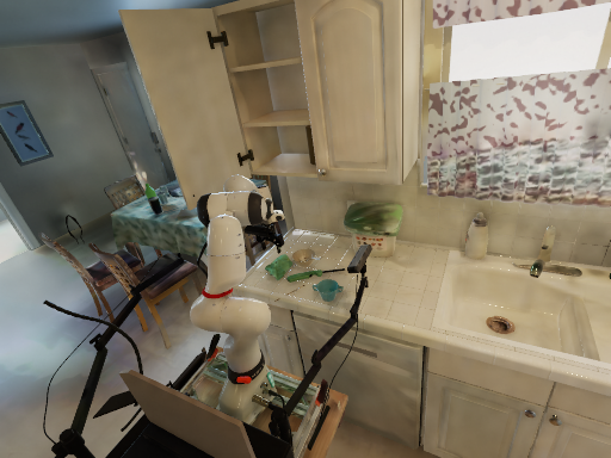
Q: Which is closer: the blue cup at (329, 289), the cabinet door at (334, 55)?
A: the cabinet door
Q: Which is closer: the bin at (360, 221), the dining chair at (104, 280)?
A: the bin
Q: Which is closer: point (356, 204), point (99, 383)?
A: point (356, 204)
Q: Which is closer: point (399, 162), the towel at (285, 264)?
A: point (399, 162)
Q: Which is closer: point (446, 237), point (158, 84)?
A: point (158, 84)
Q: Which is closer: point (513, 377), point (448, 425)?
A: point (513, 377)
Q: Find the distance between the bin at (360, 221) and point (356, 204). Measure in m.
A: 0.16 metres
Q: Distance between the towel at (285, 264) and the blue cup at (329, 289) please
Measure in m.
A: 0.34 metres
